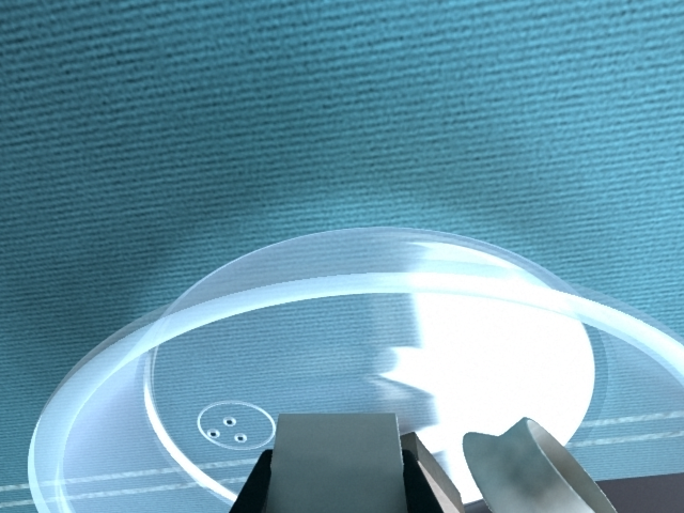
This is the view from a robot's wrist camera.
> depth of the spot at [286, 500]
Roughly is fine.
It's 9 cm away.
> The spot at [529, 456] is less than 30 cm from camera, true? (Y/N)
Y.
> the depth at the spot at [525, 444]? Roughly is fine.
16 cm from the camera.
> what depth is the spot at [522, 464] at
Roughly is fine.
Estimated at 15 cm.
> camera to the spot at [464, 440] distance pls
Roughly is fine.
Roughly 17 cm from the viewpoint.
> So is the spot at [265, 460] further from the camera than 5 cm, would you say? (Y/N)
Y.
